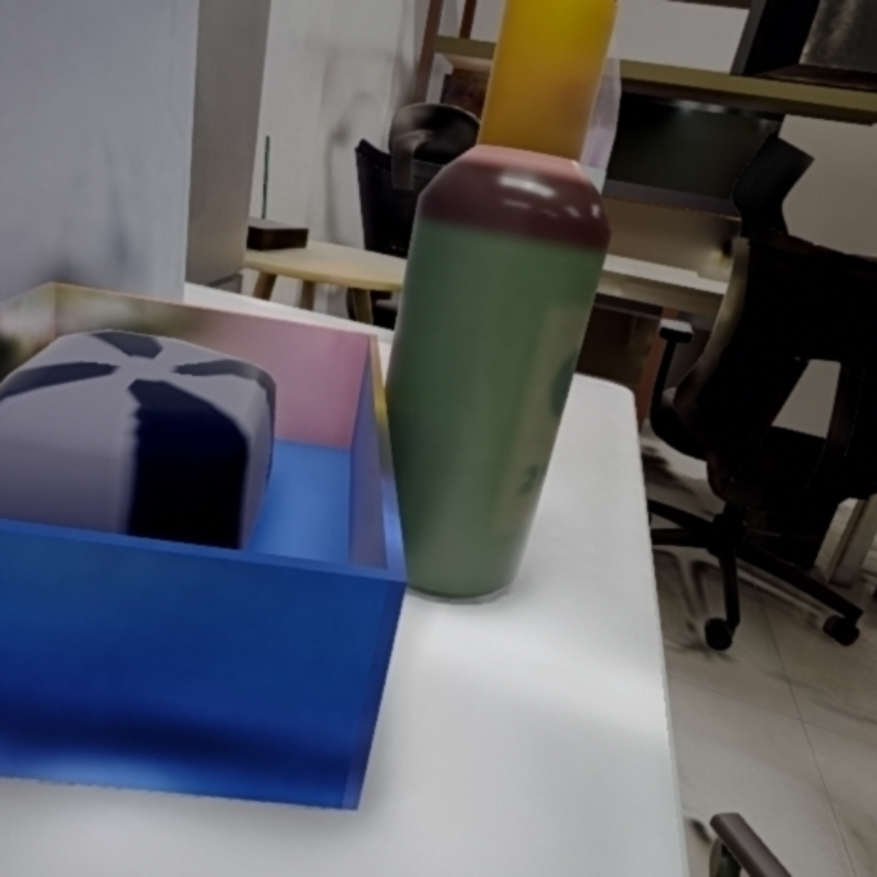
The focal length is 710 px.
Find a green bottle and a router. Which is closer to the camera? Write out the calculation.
Green bottle: at (480, 227), depth ~ 16.6 cm
Router: at (282, 235), depth ~ 143.7 cm
Compare the depths: 16.6 < 143.7
Closer to the camera: green bottle
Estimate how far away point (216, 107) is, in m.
0.922
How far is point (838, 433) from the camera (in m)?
1.479
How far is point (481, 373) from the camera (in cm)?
17.5
